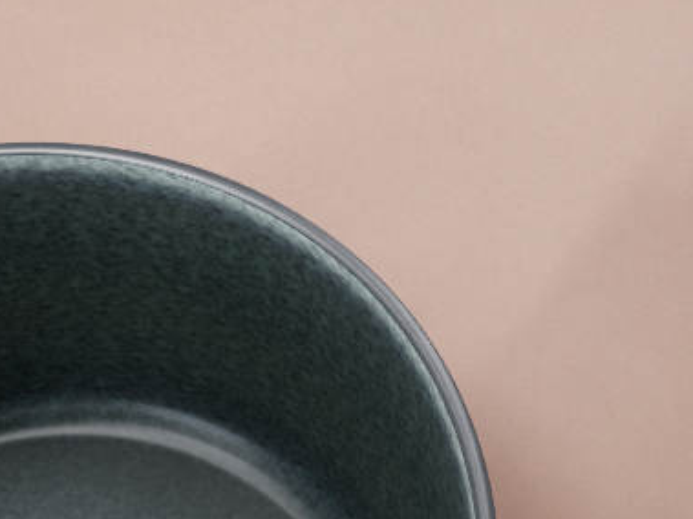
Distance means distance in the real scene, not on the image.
Measured point to point, point 189,393 and point 664,17 are 18.8 centimetres apart.
Of point 664,17 and point 4,185, the one farther from the camera is point 664,17.
The camera is separated from point 278,371 by 32.9 centimetres.
Straight-line distance, point 278,371 to point 527,15: 16.9 centimetres.
Seen from the camera, point 527,15 lies at a depth of 45.3 centimetres.
The distance between the lens and point 344,496 is 33.9 centimetres.
The direct distance between point 50,499 and point 4,185 works out to 8.1 centimetres.
